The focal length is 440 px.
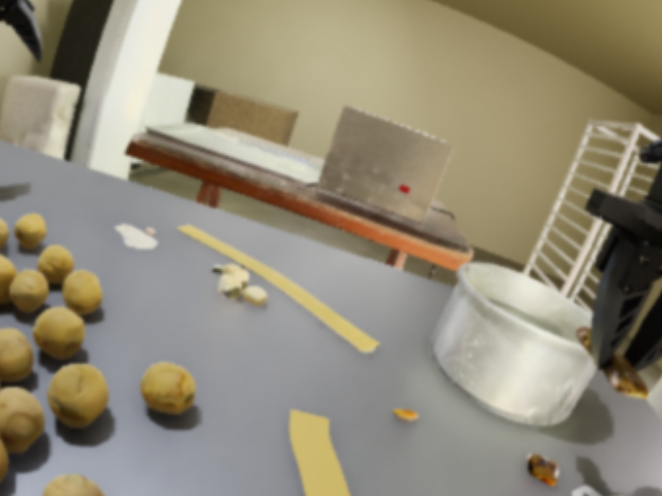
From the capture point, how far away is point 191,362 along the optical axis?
30.3 centimetres

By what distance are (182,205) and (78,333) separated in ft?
1.234

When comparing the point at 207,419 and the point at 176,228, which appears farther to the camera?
the point at 176,228

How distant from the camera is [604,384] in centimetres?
48.1

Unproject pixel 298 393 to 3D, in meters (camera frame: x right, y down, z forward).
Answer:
(-0.025, 0.107, 0.310)

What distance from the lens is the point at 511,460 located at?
0.978 ft

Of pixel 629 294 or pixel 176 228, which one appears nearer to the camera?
pixel 629 294

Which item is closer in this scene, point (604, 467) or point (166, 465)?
point (166, 465)

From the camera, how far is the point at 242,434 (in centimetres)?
25.4

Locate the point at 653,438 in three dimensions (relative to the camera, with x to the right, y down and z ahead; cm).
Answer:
(36.9, 21.9, 37.6)

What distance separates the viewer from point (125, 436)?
8.62 inches

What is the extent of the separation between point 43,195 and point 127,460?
0.418 metres

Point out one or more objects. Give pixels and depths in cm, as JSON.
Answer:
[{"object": "yellow ball", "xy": [16, 426], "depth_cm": 16.6}]

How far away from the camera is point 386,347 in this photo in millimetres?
416

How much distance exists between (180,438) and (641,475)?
0.408 metres

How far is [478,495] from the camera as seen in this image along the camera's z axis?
0.254 meters

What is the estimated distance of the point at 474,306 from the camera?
37.3 centimetres

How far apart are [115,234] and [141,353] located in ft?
0.691
